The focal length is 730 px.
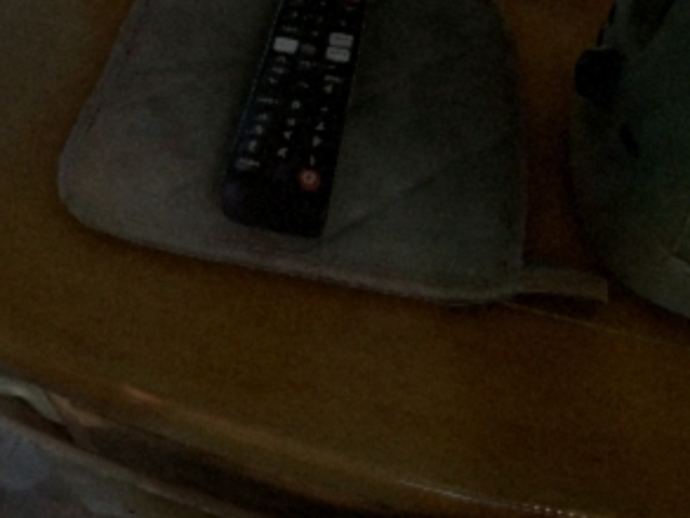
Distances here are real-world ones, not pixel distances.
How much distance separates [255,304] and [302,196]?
0.047 metres

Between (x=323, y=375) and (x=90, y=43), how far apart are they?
218mm

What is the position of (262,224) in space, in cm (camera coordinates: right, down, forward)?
(-3.3, -1.4, 29.0)

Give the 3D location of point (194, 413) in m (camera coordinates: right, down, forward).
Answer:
(-0.054, 0.058, 0.261)

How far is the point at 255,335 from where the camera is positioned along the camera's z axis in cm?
28.1

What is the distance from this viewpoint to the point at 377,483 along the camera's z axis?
26.1 cm

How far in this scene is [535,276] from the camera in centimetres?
29.5

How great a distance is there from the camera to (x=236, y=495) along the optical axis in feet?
1.475

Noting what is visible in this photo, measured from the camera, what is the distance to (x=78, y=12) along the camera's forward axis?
0.369 meters

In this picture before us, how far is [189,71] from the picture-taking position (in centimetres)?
33.6

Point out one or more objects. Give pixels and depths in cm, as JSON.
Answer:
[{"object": "black remote control", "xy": [295, 71], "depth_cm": 31.4}]

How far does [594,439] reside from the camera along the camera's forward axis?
272 mm

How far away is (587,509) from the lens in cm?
25.7
